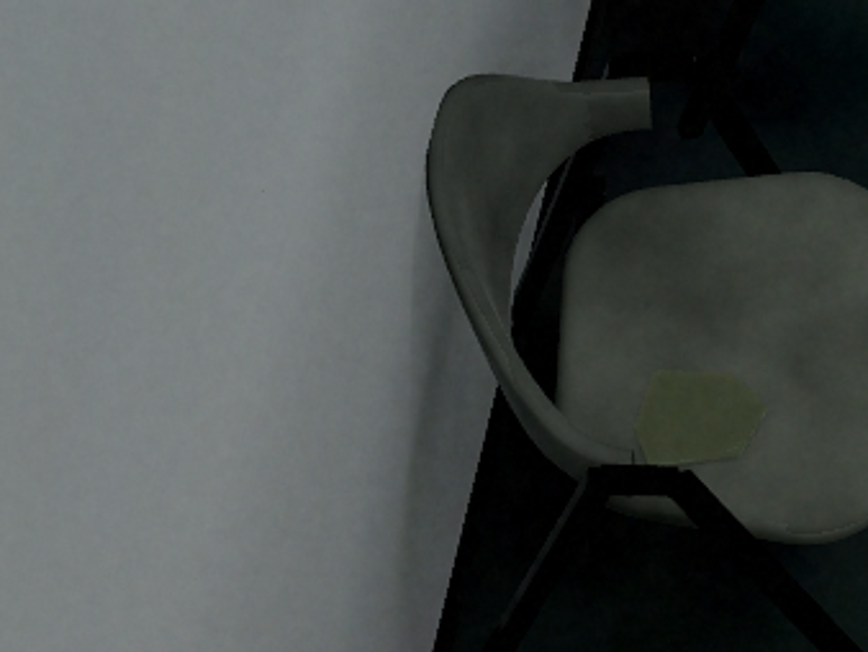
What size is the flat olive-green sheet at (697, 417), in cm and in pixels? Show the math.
Real size ≈ 12.8 cm
Opposite edges: (637, 417), (762, 417)
Apparent size = 762 - 637 = 125 px
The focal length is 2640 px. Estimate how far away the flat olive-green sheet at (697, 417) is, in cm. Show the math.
Depth = focal length · real size / apparent size = 2640 · 12.8 / 125 = 270.3 cm
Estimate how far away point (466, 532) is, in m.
3.139
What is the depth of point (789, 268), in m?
2.836
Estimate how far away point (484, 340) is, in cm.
254.7
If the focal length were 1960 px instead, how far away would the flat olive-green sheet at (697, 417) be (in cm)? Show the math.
Depth = focal length · real size / apparent size = 1960 · 12.8 / 125 = 200.7 cm
